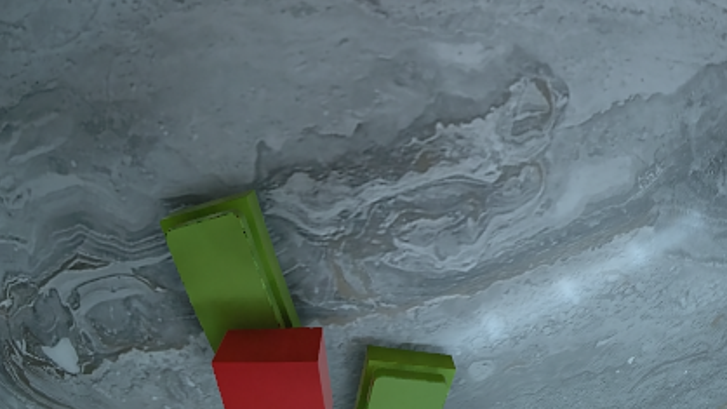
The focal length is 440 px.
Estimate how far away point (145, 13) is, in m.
0.122
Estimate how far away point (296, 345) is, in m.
0.126
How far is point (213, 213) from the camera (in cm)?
13.1
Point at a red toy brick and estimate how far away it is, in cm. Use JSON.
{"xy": [282, 382], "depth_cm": 11.9}
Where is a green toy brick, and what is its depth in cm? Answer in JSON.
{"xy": [221, 241], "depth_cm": 12.8}
